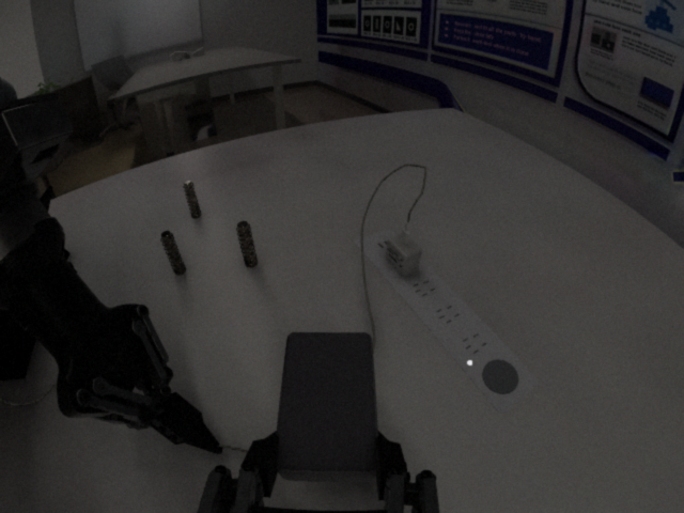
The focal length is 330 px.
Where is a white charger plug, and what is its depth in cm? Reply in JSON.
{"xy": [402, 255], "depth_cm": 34.7}
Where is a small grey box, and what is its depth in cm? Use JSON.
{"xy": [337, 416], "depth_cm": 17.7}
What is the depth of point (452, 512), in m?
0.181
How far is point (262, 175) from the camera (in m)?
0.557
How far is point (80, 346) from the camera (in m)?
0.140
